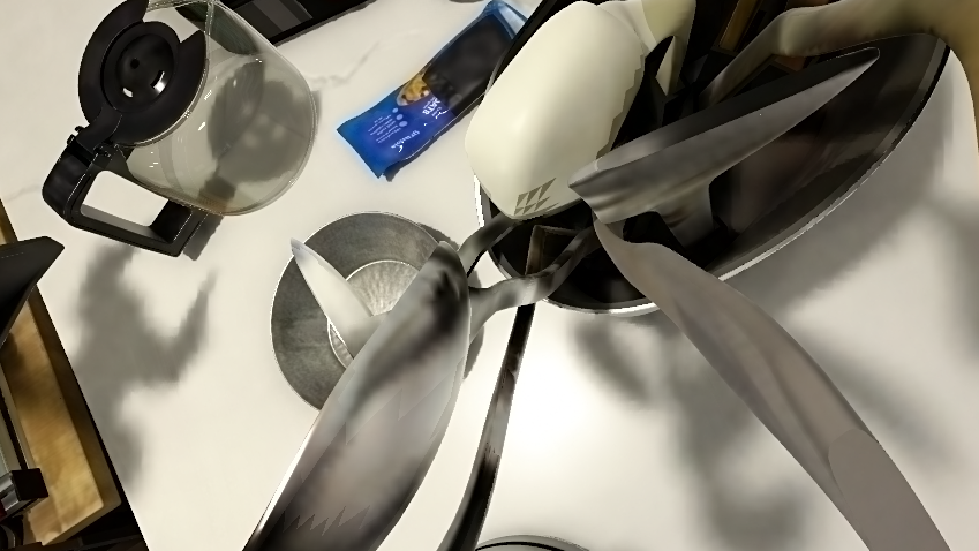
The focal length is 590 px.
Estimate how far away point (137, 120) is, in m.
0.339
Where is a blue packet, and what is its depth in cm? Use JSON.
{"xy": [447, 70], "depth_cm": 38.9}
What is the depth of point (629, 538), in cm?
34.2
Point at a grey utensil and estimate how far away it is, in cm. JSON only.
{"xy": [683, 168], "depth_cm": 16.8}
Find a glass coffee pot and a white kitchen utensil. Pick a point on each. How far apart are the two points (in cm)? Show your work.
Glass coffee pot: pixel (158, 98), depth: about 34.1 cm
White kitchen utensil: pixel (519, 127), depth: about 17.4 cm
Gap across the image: about 22.2 cm
Depth gap = 34.1 - 17.4 = 16.7 cm
Total distance = sqrt(gap across the image^2 + depth gap^2) = sqrt(22.2^2 + 16.7^2) = 27.8 cm
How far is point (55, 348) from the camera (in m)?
0.736
